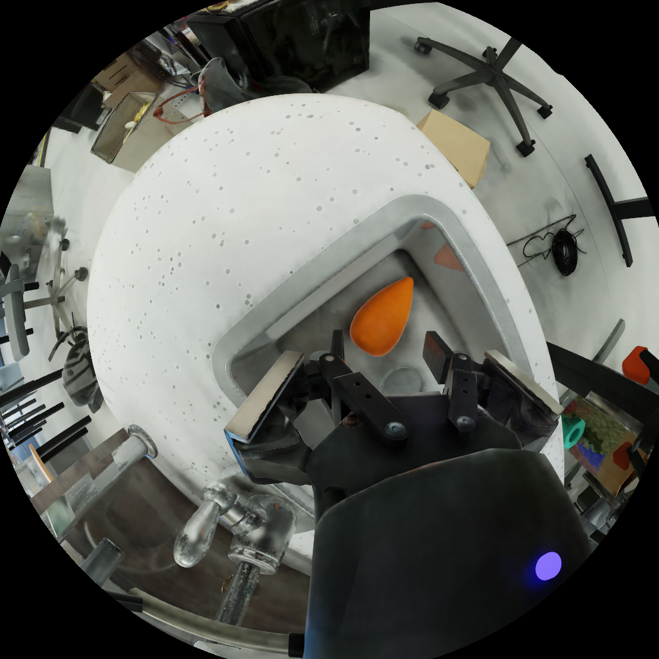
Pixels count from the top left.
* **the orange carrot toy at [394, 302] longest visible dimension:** 6.3 centimetres
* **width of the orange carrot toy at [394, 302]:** 3.5 centimetres
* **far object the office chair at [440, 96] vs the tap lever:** the office chair
